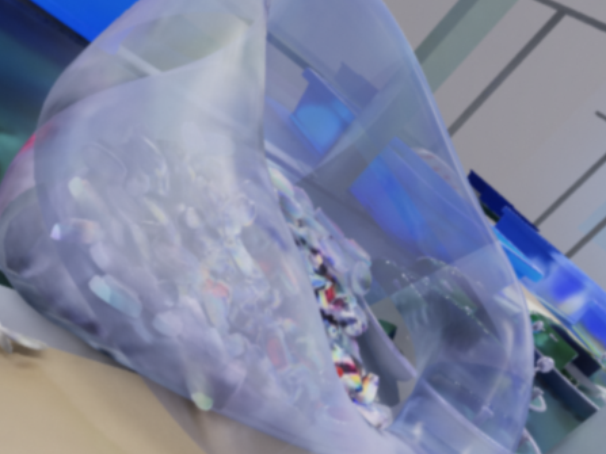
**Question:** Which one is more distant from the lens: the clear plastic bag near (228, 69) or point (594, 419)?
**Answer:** It would be point (594, 419).

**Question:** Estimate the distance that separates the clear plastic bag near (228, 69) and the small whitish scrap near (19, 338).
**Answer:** It comes to 0.106 m.

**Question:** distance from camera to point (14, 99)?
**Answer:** Close to 0.369 m.

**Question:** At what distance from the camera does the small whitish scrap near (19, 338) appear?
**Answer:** I'd say 0.190 m.

